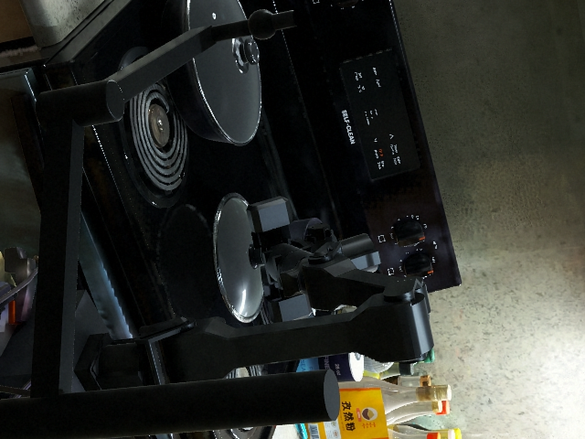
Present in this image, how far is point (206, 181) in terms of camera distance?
1.790 metres

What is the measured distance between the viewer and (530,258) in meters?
2.207

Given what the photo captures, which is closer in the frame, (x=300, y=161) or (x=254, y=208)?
(x=254, y=208)

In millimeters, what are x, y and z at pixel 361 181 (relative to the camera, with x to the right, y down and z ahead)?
(124, -68, 2042)

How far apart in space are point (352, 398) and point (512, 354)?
1.240 feet

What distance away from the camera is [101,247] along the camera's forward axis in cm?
156.1

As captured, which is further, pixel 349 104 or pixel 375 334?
pixel 349 104

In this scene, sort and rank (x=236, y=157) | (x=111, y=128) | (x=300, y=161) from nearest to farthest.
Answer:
(x=111, y=128)
(x=236, y=157)
(x=300, y=161)

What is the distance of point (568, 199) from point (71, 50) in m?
1.060

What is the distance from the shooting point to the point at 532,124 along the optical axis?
6.784 feet

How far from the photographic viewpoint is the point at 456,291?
228.3 centimetres

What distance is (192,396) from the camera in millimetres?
783

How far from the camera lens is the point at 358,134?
2.003m

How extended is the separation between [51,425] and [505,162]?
56.79 inches

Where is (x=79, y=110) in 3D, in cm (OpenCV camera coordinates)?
(-16.9, -8.7, 89.9)

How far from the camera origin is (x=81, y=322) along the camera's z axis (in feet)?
4.518

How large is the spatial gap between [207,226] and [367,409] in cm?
59.9
